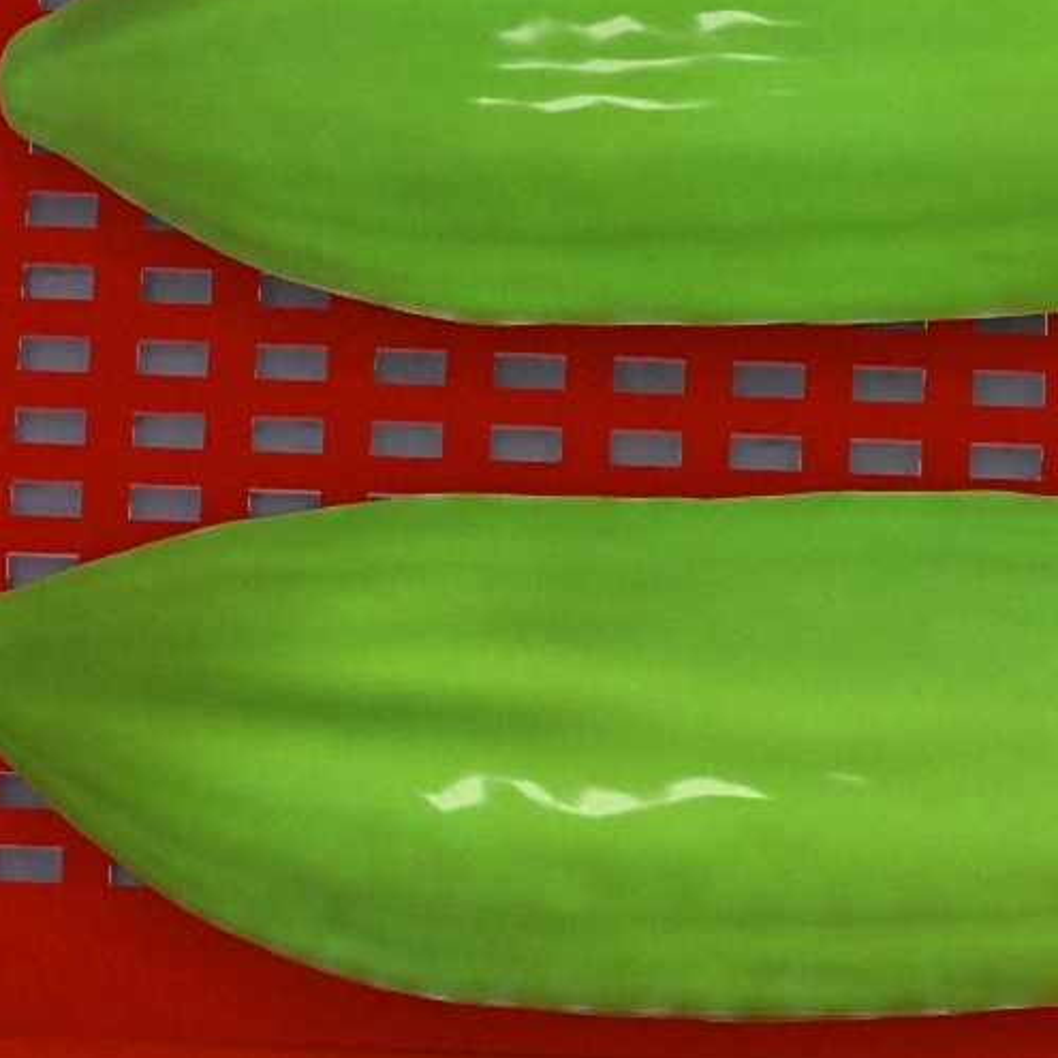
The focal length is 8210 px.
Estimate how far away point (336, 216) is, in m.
0.79
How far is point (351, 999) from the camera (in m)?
0.81
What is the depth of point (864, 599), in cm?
76.9
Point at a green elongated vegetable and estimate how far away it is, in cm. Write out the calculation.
Position in the image: (533, 787)
Opposite edges: (488, 493), (488, 1006)
Apparent size = 1006 - 493 = 513 px
Real size ≈ 4.9 cm
Distance from the camera = focal length · real size / apparent size = 8210 · 4.9 / 513 = 78.4 cm
